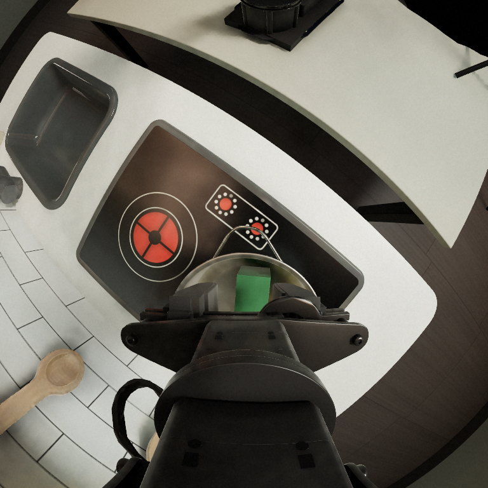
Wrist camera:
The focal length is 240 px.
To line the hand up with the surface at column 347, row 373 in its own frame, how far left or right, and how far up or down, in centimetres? right: 11.9; down: 11.6
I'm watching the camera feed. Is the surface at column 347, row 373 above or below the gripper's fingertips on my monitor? below
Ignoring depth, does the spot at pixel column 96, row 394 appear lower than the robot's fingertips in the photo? yes
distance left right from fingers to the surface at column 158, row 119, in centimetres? left: 9.1
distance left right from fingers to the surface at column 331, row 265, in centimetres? right: 8.2
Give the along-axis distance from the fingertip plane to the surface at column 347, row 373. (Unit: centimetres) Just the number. 7.7
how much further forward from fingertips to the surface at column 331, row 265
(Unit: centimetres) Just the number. 6.6
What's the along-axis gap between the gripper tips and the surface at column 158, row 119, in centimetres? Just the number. 7.5
